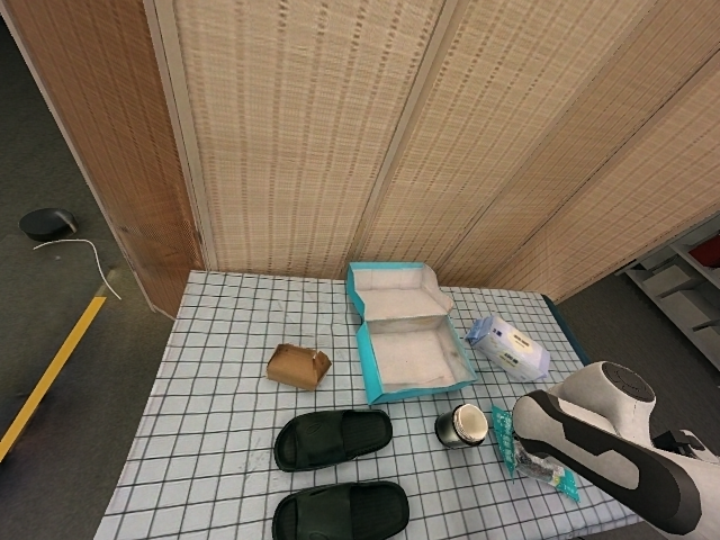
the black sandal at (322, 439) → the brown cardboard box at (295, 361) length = 17.0 cm
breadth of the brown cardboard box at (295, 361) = 13.5 cm
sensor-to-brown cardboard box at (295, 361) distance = 60.9 cm
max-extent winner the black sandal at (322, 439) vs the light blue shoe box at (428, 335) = the light blue shoe box
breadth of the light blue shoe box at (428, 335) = 29.5 cm
